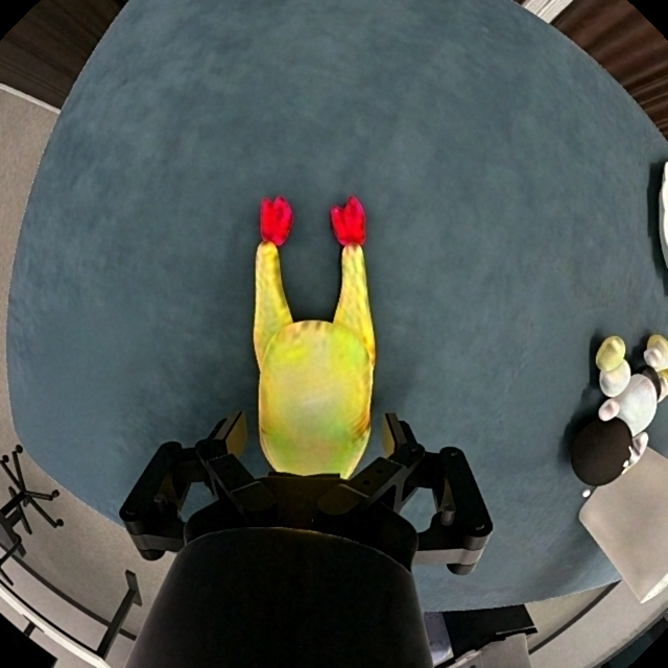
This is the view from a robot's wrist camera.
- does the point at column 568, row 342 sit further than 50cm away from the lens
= no
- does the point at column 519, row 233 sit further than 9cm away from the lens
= yes
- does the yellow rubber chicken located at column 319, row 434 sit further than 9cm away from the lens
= yes
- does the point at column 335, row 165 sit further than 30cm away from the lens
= no
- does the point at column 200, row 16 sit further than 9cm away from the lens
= yes
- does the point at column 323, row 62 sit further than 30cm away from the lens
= no
